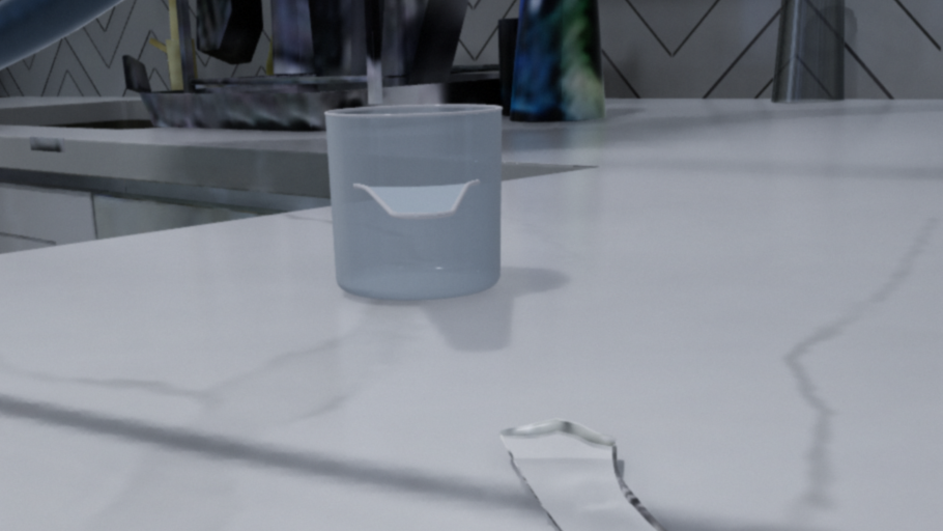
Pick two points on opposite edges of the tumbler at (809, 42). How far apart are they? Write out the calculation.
Actual size ≈ 6.1 cm
Edges: (777, 42), (844, 42)
Size in pixels = 844 - 777 = 67 px
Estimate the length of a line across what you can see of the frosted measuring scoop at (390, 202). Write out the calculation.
Actual size ≈ 4.5 cm
Edges: (331, 204), (501, 200)
Size in pixels = sqrt((501 - 331)^2 + (204 - 200)^2) = 170 px
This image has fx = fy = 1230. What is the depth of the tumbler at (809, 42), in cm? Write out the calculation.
Depth = focal length * actual size / size in pixels = 1230 * 6.1 / 67 = 112.0 cm
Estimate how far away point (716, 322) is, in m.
0.29
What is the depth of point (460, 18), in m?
1.06
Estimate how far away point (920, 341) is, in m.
0.27
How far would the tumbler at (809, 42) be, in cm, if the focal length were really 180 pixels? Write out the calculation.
Depth = focal length * actual size / size in pixels = 180 * 6.1 / 67 = 16.4 cm
